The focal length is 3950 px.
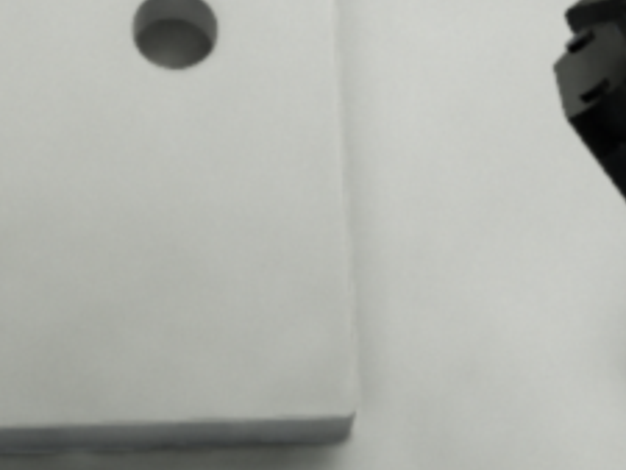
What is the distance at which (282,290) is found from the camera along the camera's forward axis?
2.490 ft

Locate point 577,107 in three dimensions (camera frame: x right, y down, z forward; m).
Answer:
(0.039, -0.019, 0.588)

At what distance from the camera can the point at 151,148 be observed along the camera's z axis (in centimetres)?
76.7

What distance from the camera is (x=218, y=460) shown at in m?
0.76

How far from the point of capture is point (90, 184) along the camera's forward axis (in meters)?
0.76

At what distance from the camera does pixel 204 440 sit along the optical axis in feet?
2.49

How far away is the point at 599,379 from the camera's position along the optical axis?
771mm

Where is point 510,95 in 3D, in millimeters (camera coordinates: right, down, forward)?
(40, -28, 791)

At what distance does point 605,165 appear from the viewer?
0.58 meters

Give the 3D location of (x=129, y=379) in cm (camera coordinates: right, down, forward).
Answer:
(-3.5, 2.7, 75.1)

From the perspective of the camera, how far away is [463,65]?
2.601 feet

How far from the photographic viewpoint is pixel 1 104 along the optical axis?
76.8cm
